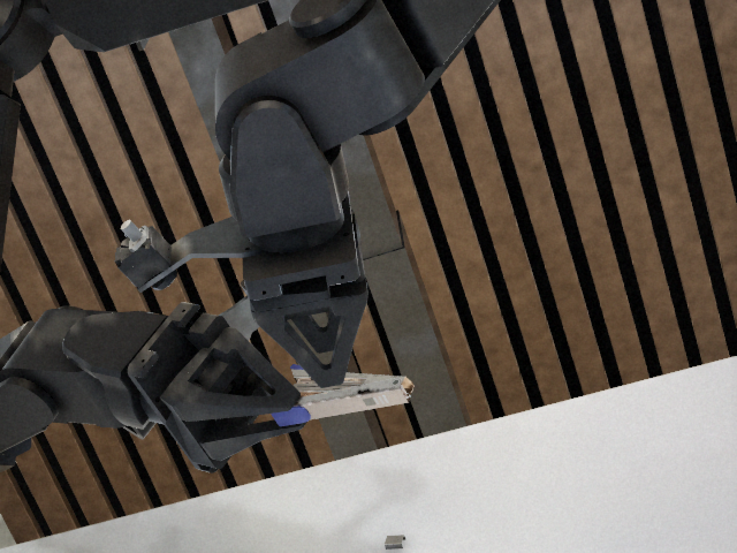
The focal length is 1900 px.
Range to the surface at <152, 118>? Round it. Tell me briefly.
Answer: The surface at <152, 118> sits about 2.5 metres away.
Does the surface at <215, 300> sit beyond the 1 metre mark from the camera? Write 1 for yes and 0 for no.
Answer: 1
Under 0.5 metres from the camera, the stapler near <387, 389>? Write 1 for yes and 0 for no.
Answer: 0
